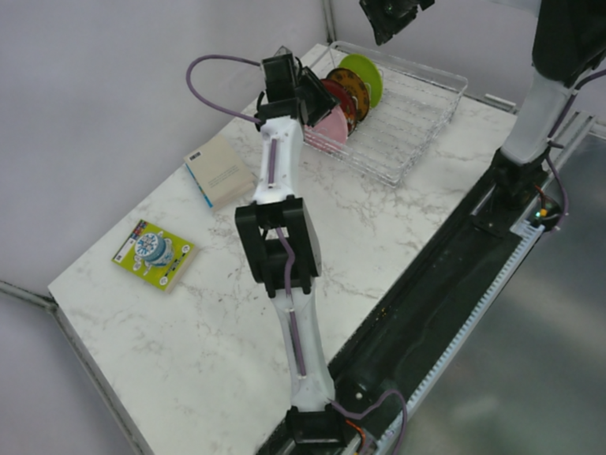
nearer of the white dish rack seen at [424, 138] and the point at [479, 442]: The point at [479, 442].
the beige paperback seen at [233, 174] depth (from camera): 38.3 in.
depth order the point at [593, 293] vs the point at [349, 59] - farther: The point at [349, 59].
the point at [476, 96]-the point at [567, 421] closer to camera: The point at [567, 421].
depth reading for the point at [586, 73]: 20.6 in.
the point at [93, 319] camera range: 35.4 in.
